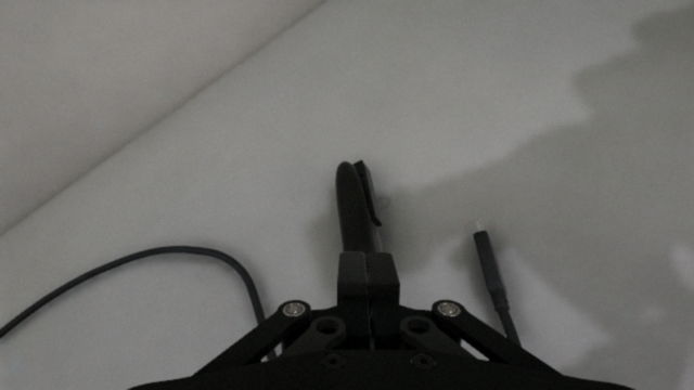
- Estimate the sideways and vertical offset of the black data cable seen at (x=12, y=324) from the gripper's line of sight.
Options: 217 millimetres to the right, then 96 millimetres up | 217 millimetres to the right, then 96 millimetres down | 217 millimetres to the left, then 96 millimetres up | 217 millimetres to the left, then 96 millimetres down
- 217 millimetres to the left, then 96 millimetres down
- In the gripper's frame, where vertically is the spot at (x=27, y=284) compared with the gripper's line of pointing?
Options: 86 millimetres up | 86 millimetres down
- 86 millimetres down
- Still short of the black data cable seen at (x=12, y=324) after the jaws advance 54 millimetres straight ahead?
Options: Yes | No
- Yes
- Is the spot at (x=280, y=229) located at the right of the gripper, in this picture?
Options: No | Yes
- No
- For alignment with the spot at (x=27, y=284), what lateral step should the arm take?
Options: 229 millimetres to the right | 229 millimetres to the left
- 229 millimetres to the left
